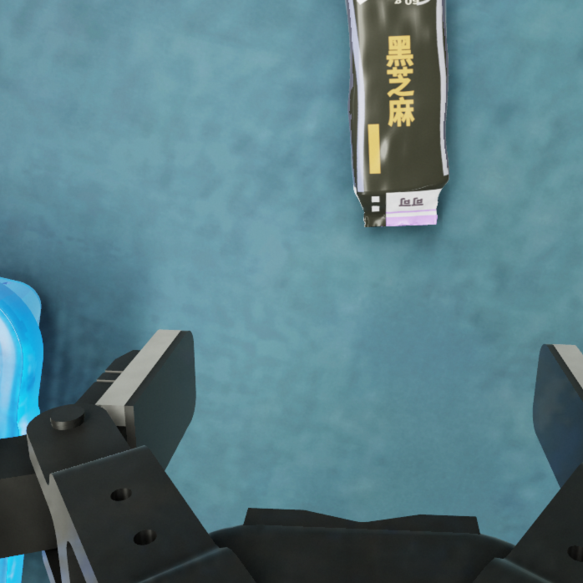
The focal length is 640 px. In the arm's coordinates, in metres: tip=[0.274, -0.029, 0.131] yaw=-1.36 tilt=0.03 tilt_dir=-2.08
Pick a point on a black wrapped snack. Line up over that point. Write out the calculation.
Black wrapped snack: at (382, 166)
Spot straight below the gripper: (361, 191)
Gap right in the picture ≈ 0.010 m
Gap up in the picture ≈ 0.014 m
Picture right, in the arm's axes = (cos(yaw), sin(yaw)) = (cos(-1.36), sin(-1.36)) = (0.209, -0.978)
Picture up, in the arm's axes = (-sin(yaw), cos(yaw)) = (0.978, 0.209)
Move = gap right × picture right + gap up × picture up = 0.010 × (0.209, -0.978) + 0.014 × (0.978, 0.209) = (0.016, -0.007) m
New position = tip + move = (0.274, -0.029) + (0.016, -0.007) = (0.290, -0.036) m
Distance to move = √(0.016² + (-0.007)²) = 0.017 m
Lined up before the move (within 0.02 m)? 0.017 < 0.02, so yes
